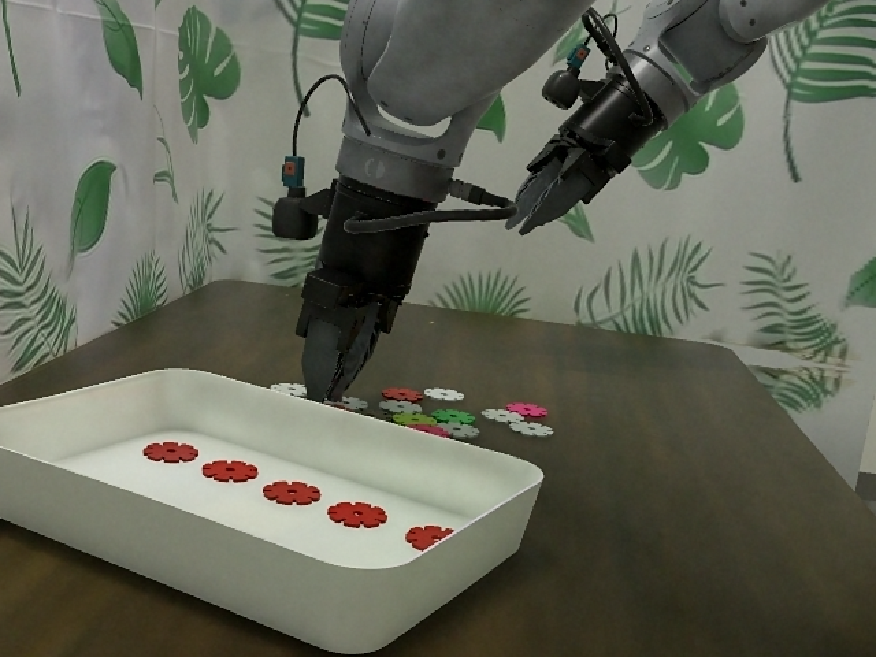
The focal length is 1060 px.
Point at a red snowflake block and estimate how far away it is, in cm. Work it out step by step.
Position in the image: (275, 490)
Opposite edges: (264, 492), (319, 492)
Size in the image = 319 - 264 = 55 px
Actual size ≈ 3.1 cm
Distance from the camera = focal length × actual size / size in the image = 1060 × 3.1 / 55 = 59.7 cm
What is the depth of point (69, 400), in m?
0.60
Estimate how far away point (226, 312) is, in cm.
105.3
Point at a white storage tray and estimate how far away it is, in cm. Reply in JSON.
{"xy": [320, 585], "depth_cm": 41.7}
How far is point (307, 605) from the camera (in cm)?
42.4
